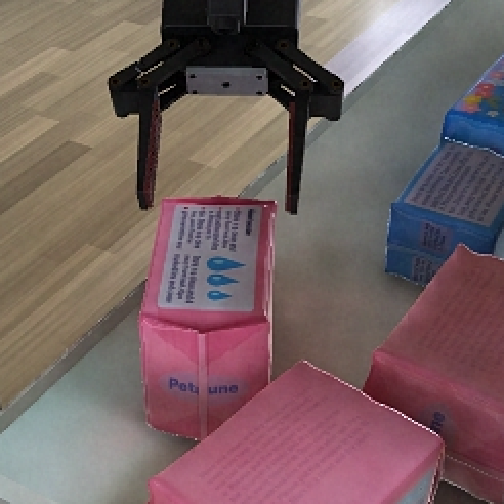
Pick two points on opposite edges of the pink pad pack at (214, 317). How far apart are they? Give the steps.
Real size ≈ 7.7 cm
Endpoints: (139, 315), (272, 319)
Apparent size = √((272 − 139)² + (319 − 315)²) = 133 px
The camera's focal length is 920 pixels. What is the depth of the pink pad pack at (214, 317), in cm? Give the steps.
Distance = focal length × real size ÷ apparent size = 920 × 7.7 ÷ 133 = 53.3 cm
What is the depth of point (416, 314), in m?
0.563
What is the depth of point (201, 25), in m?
0.613
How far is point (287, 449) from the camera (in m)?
0.479
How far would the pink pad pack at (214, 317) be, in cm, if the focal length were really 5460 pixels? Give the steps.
Distance = focal length × real size ÷ apparent size = 5460 × 7.7 ÷ 133 = 316.1 cm
